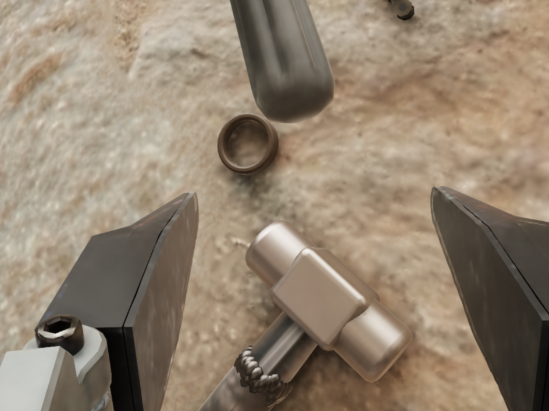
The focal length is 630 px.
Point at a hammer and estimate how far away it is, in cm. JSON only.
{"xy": [302, 292], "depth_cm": 27.6}
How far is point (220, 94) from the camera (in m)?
0.345
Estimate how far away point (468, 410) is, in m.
0.272
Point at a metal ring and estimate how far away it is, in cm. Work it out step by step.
Pixel: (232, 126)
Edge pixels: (235, 172), (260, 115)
Size in the image = √((260 - 235)² + (172 - 115)²) = 62 px
Physical size ≈ 3.1 cm
Distance = focal length · physical size / size in the image = 630 · 3.1 / 62 = 31.5 cm
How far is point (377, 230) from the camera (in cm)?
30.0
